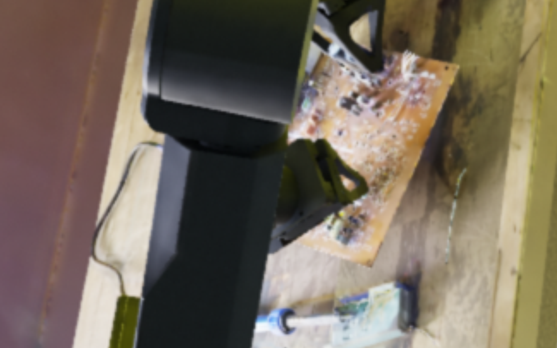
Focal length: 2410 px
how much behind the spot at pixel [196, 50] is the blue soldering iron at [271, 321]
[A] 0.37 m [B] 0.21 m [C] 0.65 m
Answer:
[C]
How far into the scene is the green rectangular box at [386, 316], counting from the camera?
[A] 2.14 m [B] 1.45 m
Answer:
[A]
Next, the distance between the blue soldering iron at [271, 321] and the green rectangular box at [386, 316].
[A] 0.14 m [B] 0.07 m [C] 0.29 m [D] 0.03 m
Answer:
[A]
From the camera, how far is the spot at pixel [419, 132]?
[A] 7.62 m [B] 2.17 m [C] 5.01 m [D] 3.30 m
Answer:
[B]
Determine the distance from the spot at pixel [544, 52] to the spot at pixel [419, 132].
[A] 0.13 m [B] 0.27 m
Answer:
[A]
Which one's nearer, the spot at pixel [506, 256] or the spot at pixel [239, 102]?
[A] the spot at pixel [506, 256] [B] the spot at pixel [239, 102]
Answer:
[B]
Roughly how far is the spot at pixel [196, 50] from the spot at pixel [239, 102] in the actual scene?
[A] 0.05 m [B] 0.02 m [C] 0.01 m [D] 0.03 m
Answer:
[A]
